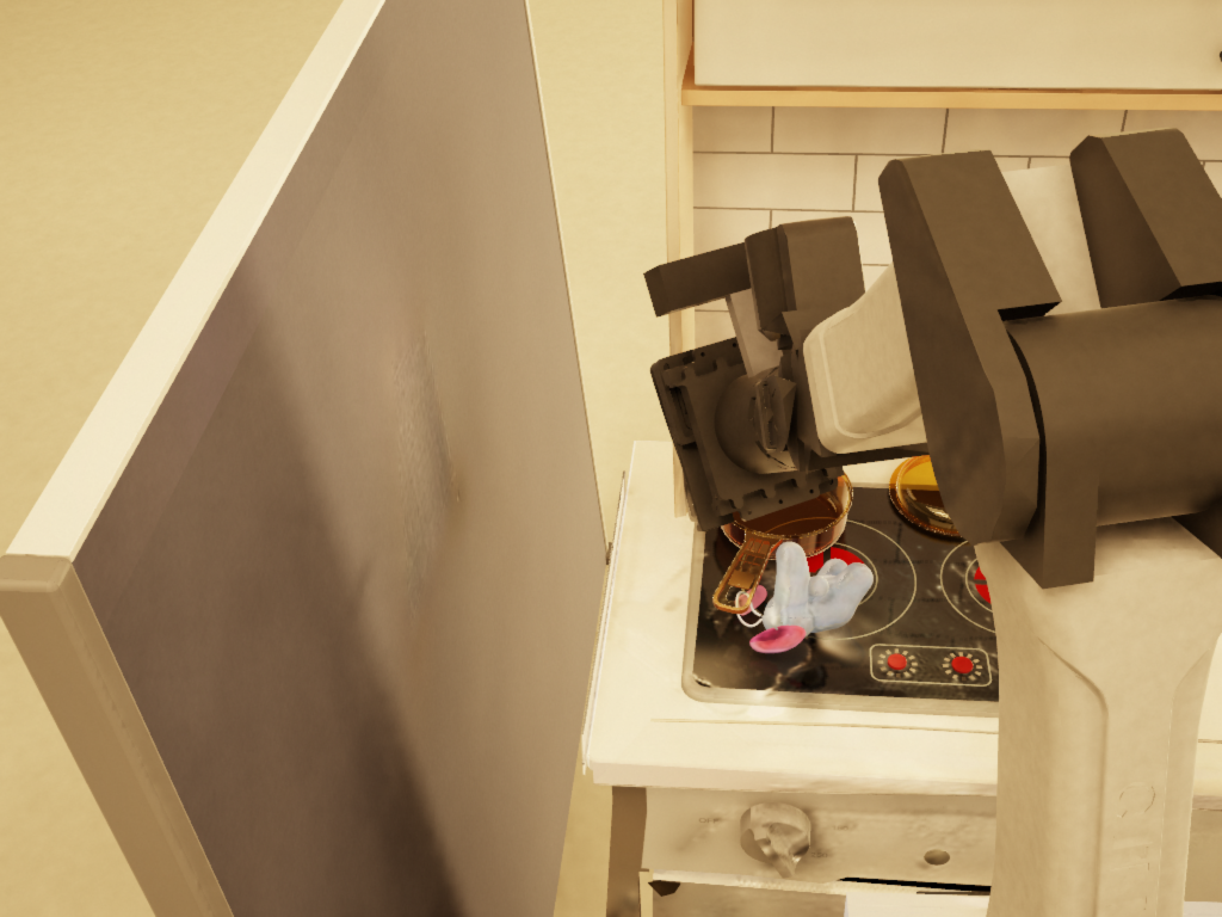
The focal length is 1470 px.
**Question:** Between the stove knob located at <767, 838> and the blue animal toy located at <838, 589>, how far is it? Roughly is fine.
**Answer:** 0.15 m

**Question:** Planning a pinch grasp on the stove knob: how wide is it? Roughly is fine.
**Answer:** 0.04 m

